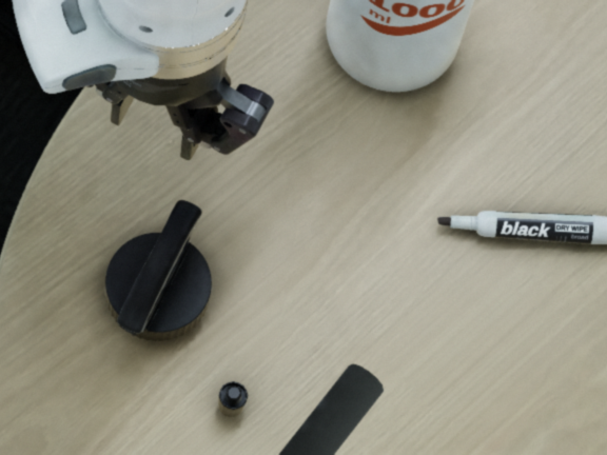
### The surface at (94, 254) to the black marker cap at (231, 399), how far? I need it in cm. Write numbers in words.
Fourteen centimetres.

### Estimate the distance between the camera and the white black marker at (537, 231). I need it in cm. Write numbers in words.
One hundred ninety-one centimetres.

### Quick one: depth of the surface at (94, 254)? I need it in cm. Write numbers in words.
One hundred ninety centimetres.

